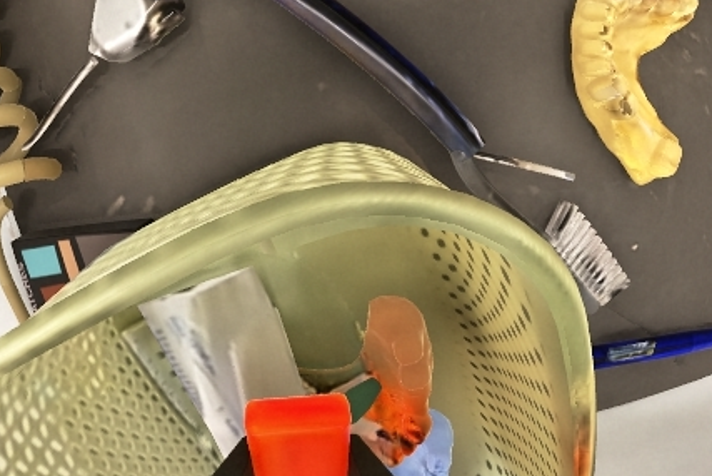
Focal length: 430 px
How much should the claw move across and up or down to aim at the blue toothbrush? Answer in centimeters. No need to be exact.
3 to the right / 9 up
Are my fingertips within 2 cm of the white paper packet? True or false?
false
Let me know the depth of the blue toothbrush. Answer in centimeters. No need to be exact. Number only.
11
